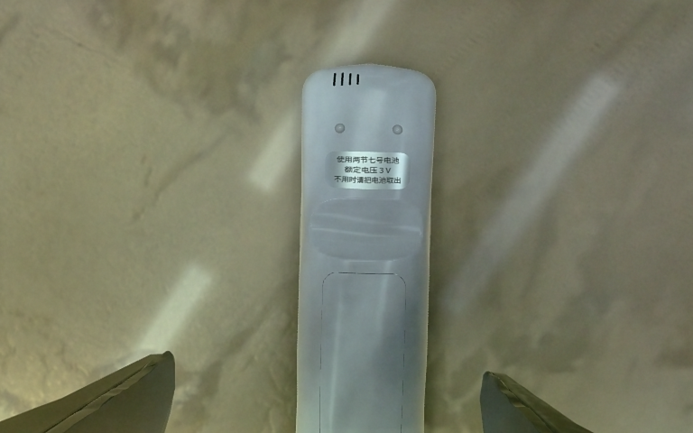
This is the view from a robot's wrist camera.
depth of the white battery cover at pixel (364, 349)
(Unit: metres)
Seen from the camera, the white battery cover at pixel (364, 349) lies at a depth of 0.185 m.
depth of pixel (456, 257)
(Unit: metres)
Seen from the camera, pixel (456, 257) lies at a depth of 0.205 m.
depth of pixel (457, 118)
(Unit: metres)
Seen from the camera, pixel (457, 118) lies at a depth of 0.203 m.
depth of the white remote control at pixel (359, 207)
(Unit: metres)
Seen from the camera, the white remote control at pixel (359, 207) lies at a depth of 0.185 m.
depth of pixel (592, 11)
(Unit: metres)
Seen from the camera, pixel (592, 11) lies at a depth of 0.200 m.
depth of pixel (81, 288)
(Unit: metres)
Seen from the camera, pixel (81, 288) lies at a depth of 0.209 m.
